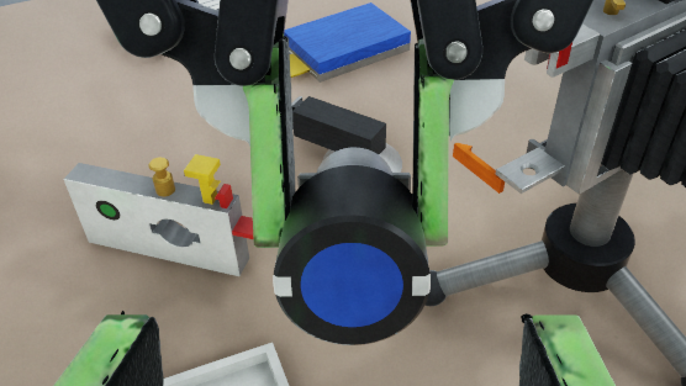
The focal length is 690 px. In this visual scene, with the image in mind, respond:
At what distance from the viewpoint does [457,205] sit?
1.518 feet

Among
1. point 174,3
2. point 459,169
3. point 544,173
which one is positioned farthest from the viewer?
point 459,169

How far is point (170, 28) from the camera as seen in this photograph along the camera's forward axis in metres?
0.15

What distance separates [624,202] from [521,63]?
0.582 feet

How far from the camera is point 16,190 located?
1.582 feet

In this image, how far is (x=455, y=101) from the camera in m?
0.15

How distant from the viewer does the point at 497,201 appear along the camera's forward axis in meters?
0.46

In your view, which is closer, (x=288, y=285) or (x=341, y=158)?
(x=288, y=285)

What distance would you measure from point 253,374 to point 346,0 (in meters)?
0.42

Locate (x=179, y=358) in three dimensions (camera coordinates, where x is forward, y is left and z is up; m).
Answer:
(0.379, 0.089, -0.091)

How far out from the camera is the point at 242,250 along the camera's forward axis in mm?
416

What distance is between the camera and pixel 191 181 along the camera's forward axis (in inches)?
19.10

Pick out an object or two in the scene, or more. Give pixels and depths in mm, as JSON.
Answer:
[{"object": "rectangular block", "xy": [331, 51], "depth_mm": 571}, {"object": "grey rectangular plate", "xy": [117, 212], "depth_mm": 413}, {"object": "lens", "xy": [351, 212], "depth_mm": 142}]

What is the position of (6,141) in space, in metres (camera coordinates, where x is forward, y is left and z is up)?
(0.523, 0.251, 0.039)

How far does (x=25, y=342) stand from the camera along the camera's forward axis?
0.39 meters

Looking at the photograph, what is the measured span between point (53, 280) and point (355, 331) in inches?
12.71

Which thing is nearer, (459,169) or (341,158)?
(341,158)

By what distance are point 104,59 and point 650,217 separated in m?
0.46
